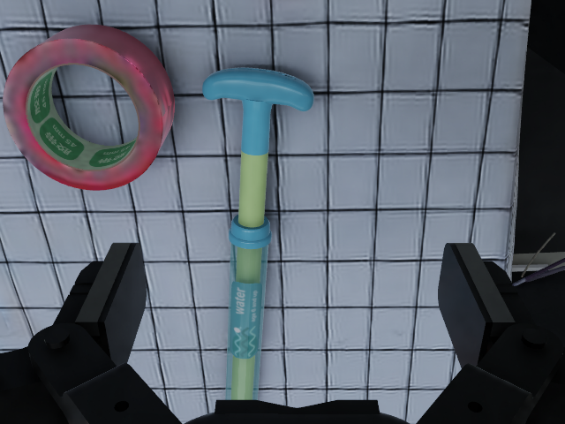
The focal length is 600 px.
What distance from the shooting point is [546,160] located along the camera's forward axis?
106.4 cm

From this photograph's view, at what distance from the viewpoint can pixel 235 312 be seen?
0.502 metres

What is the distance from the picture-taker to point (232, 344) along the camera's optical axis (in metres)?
0.521

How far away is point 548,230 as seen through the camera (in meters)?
1.132

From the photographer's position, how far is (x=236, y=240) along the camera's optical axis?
0.468 meters

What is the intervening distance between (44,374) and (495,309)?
0.098 m

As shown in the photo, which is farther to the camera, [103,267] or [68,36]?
[68,36]

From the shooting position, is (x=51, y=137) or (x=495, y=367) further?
(x=51, y=137)

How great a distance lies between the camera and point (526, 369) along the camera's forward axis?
120mm

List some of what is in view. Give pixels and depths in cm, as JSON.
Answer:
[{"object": "red tape roll", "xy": [65, 162], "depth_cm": 42.5}]

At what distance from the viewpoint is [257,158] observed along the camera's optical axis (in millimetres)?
440

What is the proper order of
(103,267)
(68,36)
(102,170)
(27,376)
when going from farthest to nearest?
1. (102,170)
2. (68,36)
3. (103,267)
4. (27,376)

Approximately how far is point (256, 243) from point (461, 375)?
1.177 feet

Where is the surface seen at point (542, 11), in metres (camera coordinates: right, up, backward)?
(0.298, 0.230, -0.689)

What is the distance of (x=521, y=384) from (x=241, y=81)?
33.0 cm

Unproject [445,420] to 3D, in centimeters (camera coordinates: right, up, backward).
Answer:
(2.8, -3.5, -10.2)

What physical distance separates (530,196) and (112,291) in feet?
3.528

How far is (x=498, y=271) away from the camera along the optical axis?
15.9 cm
